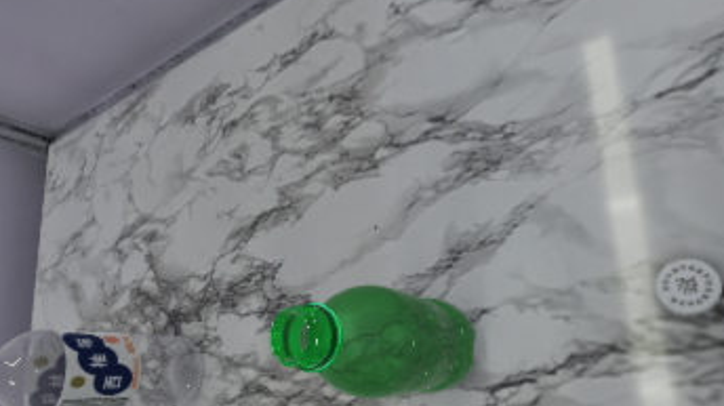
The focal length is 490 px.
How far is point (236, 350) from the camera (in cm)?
46.4
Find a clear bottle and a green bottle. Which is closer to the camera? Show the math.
Clear bottle: pixel (93, 364), depth ≈ 39.7 cm
Green bottle: pixel (367, 343), depth ≈ 23.1 cm
Compare the depths: 23.1 < 39.7
Answer: green bottle
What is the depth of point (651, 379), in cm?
26.9
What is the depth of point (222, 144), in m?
0.53
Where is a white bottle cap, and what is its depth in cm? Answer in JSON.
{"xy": [676, 287], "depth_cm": 25.9}
